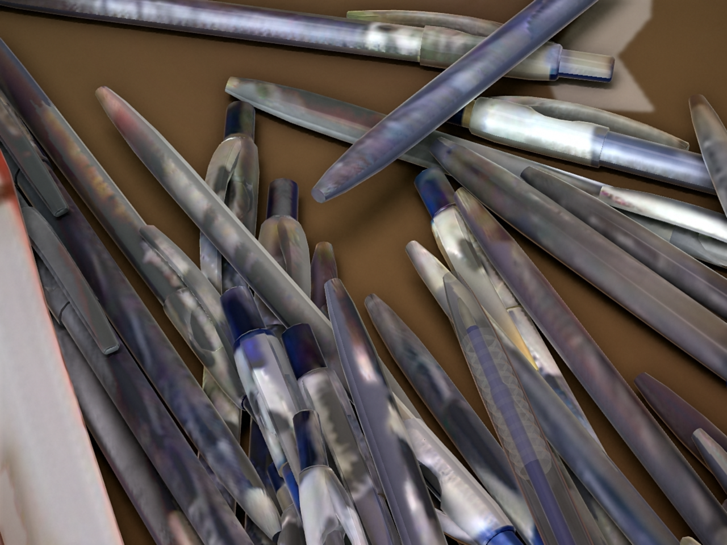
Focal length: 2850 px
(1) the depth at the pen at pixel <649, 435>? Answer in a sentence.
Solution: Looking through the camera, the pen at pixel <649, 435> is about 0.563 m away.
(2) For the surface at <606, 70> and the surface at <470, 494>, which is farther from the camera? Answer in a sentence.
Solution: Measured from the camera, the farther of the surface at <606, 70> and the surface at <470, 494> is the surface at <606, 70>.
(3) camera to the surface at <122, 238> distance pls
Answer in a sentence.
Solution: The z-distance from the camera to the surface at <122, 238> is 0.595 m.
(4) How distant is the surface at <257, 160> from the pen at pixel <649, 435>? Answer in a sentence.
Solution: The distance from the pen at pixel <649, 435> to the surface at <257, 160> is 0.111 m.
